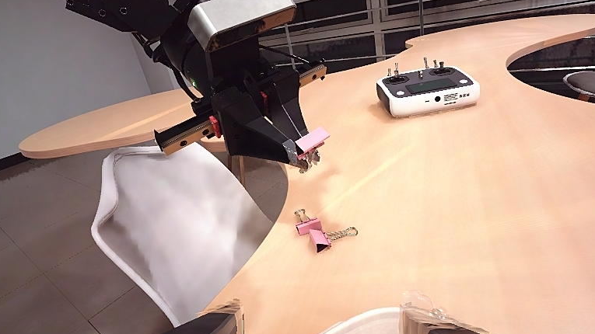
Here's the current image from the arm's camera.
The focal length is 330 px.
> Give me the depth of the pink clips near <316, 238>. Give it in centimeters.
around 32 cm
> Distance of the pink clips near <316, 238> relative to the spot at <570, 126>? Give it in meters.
around 0.41 m
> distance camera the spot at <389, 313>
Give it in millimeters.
around 182 mm
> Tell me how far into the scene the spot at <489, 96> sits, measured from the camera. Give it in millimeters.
around 635 mm
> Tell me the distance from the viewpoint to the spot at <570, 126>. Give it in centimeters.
around 45 cm
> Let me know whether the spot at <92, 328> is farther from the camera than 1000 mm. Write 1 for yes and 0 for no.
1
